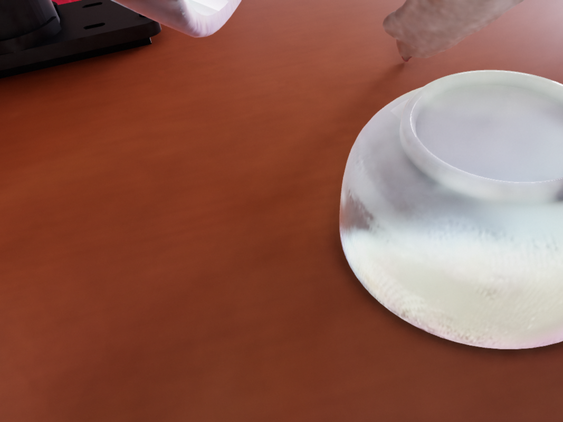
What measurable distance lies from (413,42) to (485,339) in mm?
169

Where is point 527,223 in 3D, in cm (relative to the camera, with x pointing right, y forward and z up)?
(7.3, 13.9, -0.4)

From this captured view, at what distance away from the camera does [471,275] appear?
0.144 metres

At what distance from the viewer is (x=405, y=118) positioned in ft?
0.550

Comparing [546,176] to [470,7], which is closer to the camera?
[546,176]

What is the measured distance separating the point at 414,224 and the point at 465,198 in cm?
1.8

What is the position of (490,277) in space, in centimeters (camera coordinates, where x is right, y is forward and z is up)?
(6.3, 14.2, -2.0)

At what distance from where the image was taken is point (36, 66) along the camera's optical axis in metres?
0.340

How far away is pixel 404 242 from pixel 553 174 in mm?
51

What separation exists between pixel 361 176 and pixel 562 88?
80 mm

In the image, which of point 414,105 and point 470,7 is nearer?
point 414,105

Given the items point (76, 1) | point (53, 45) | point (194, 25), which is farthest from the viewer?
point (76, 1)

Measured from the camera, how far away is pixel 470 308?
0.151 metres

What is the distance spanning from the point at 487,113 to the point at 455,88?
0.018m

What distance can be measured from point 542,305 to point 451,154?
5.5 cm

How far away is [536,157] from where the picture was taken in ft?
0.504

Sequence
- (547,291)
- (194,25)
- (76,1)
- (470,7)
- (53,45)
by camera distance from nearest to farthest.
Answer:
(194,25) → (547,291) → (470,7) → (53,45) → (76,1)

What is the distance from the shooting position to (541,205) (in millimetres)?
141

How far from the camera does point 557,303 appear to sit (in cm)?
14.4

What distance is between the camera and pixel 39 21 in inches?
13.03

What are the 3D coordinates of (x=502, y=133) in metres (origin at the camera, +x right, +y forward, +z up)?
(0.077, 0.164, 0.027)

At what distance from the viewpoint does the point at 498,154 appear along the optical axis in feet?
0.513

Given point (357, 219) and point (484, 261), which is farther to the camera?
point (357, 219)
